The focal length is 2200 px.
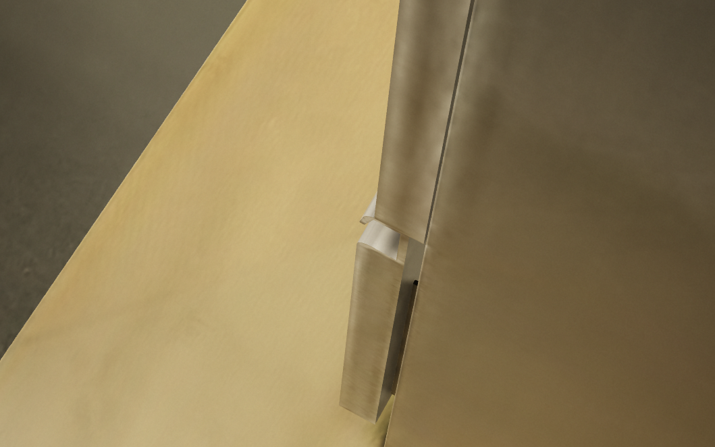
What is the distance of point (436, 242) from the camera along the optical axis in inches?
30.80

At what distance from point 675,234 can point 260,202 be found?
0.523m

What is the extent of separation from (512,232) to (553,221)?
3.1 cm

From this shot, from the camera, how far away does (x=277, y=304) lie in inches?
45.08

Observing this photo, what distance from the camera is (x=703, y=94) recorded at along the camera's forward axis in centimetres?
56.7

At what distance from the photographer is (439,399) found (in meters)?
0.973

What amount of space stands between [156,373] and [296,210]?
114 millimetres

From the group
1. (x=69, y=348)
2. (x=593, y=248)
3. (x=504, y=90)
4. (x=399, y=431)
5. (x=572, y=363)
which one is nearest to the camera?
(x=504, y=90)

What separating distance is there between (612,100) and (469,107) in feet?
0.218

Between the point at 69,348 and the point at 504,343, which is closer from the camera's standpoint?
the point at 504,343

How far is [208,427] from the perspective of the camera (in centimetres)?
112.3

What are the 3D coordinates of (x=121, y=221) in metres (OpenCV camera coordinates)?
(-0.124, -0.001, 1.156)

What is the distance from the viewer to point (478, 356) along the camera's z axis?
2.896 ft

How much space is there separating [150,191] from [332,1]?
147 mm

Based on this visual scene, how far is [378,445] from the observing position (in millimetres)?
1124

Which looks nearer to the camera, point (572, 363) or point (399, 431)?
point (572, 363)

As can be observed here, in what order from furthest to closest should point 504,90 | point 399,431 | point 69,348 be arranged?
point 69,348
point 399,431
point 504,90

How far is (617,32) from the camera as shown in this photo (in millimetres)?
561

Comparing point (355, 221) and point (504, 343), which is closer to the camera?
point (504, 343)

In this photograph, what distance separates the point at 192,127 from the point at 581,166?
546 millimetres

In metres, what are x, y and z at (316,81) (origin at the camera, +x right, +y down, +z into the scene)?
(-0.022, -0.077, 1.185)

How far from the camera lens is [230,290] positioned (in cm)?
114.7

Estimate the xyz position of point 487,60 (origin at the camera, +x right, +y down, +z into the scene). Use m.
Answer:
(0.036, -0.046, 0.618)
